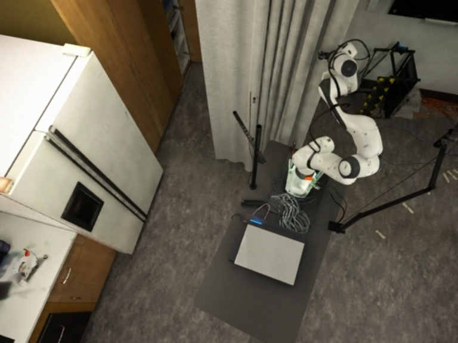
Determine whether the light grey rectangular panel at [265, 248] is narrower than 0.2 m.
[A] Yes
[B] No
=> [B]
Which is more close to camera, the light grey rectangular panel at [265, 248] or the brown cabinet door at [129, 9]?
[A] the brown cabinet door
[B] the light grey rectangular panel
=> [B]
